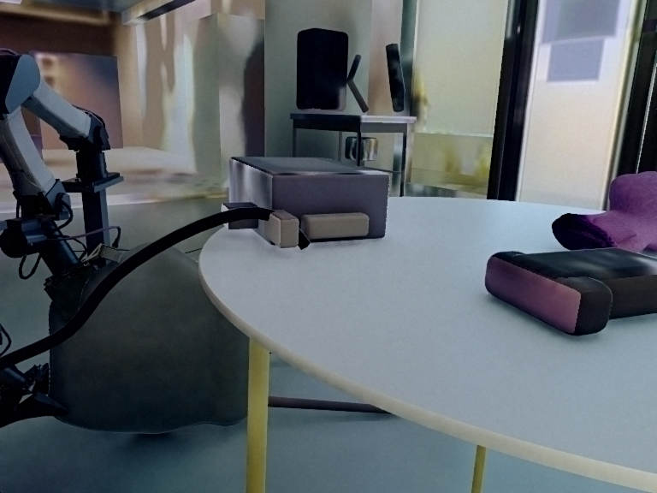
- Need the farther of the black gadget at (607, 283) and the spot at (548, 461) from the camera.
= black gadget at (607, 283)
- Of the spot at (445, 312) and the spot at (524, 389), which lies nearer to the camera?
= spot at (524, 389)
- Who's farther from the camera here, the spot at (361, 223) or the spot at (548, 238)?
= spot at (548, 238)
- Please tell me the depth of the spot at (24, 437) as seen from the camera. In millimeters, please.
= 1208
- Estimate the distance between the camera and the spot at (317, 193). In millimeters, please.
= 358
